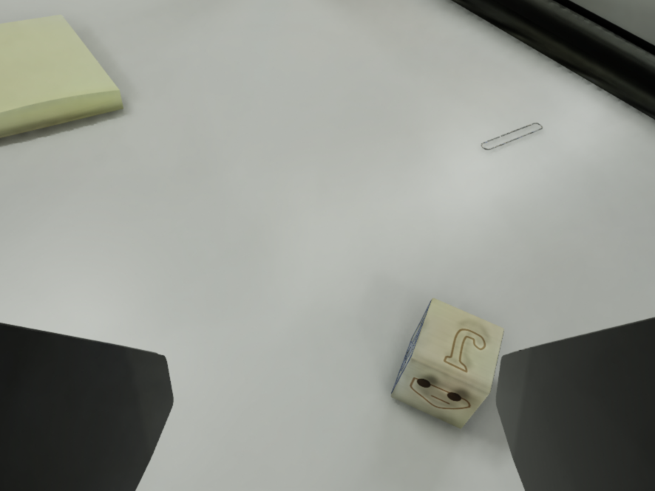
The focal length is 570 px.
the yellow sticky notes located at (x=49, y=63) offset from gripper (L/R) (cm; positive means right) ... -15.2
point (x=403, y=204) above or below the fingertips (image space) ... above
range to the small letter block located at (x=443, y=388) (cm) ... 19.6
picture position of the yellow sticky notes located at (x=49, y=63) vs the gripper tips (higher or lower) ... higher
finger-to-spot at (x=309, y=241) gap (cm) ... 15.3
